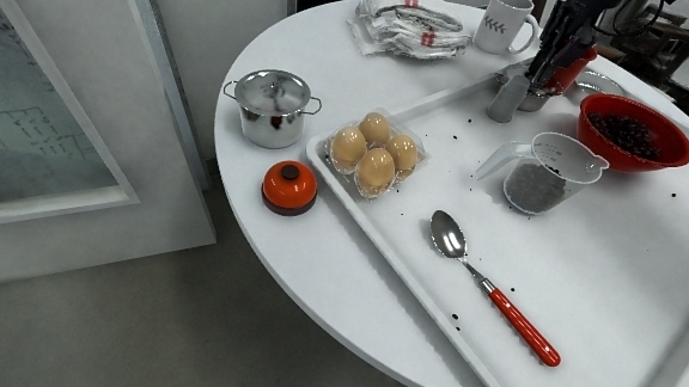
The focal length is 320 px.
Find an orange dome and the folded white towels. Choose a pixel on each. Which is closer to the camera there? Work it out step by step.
Orange dome: pixel (291, 192), depth ≈ 37.2 cm
Folded white towels: pixel (418, 43), depth ≈ 60.8 cm
Comparison: 37.2 < 60.8
Closer to the camera: orange dome
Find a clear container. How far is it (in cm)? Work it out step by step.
Pixel: (542, 170)
Opposite edges: (516, 206), (564, 135)
Apparent size = √((564 − 516)² + (206 − 135)²) = 86 px
True size ≈ 10.8 cm
Distance from the camera = focal length × true size / apparent size = 320 × 10.8 / 86 = 40.2 cm
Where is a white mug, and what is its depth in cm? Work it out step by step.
Pixel: (495, 35)
Opposite edges: (483, 14), (535, 38)
Apparent size = √((535 − 483)² + (38 − 14)²) = 57 px
True size ≈ 11.6 cm
Distance from the camera = focal length × true size / apparent size = 320 × 11.6 / 57 = 65.1 cm
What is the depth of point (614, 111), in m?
0.549
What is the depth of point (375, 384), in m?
0.934
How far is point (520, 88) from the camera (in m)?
0.501
